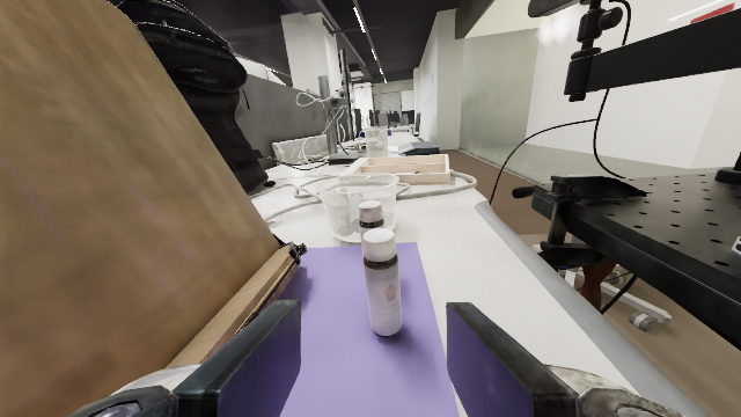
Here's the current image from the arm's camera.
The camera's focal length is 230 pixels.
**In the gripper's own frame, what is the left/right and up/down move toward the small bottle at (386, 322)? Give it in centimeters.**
right 1.0 cm, down 3.8 cm

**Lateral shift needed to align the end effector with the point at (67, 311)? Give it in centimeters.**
left 14.2 cm

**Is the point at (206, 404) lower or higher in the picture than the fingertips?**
lower

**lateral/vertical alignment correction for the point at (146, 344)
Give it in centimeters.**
left 12.5 cm, down 3.6 cm

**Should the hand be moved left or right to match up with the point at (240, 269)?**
left

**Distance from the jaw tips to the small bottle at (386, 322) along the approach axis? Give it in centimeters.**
8.9 cm

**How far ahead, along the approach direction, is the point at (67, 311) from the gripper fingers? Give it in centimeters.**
3.7 cm

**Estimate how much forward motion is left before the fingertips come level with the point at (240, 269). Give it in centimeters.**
12.8 cm

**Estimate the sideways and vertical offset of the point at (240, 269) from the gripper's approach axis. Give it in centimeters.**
left 11.4 cm, down 1.1 cm

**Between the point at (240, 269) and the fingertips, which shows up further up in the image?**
the point at (240, 269)

